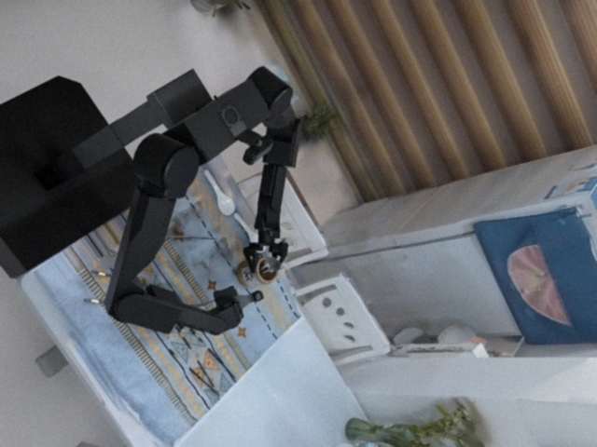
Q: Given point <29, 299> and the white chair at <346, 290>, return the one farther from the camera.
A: white chair at <346, 290>
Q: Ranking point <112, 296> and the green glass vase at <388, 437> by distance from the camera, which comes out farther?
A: green glass vase at <388, 437>
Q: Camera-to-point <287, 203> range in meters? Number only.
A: 2.21
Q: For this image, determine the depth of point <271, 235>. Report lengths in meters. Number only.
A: 2.07
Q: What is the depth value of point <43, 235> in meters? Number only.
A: 2.24
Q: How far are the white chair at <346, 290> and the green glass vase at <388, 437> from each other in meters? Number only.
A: 0.54
